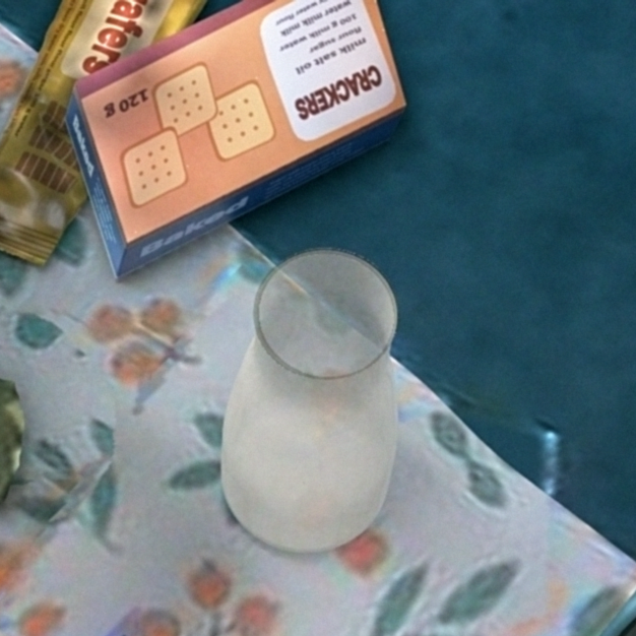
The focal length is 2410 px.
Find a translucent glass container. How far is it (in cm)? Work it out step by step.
Pixel: (344, 317)
Edges: (228, 400), (396, 400)
Span in the image = 396 − 228 = 168 px
Actual span ≈ 7.7 cm
Distance from the camera = focal length × actual span / span in the image = 2410 × 7.7 / 168 = 110.5 cm
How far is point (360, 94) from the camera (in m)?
1.207
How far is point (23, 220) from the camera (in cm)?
121.3
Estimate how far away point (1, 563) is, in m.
1.152
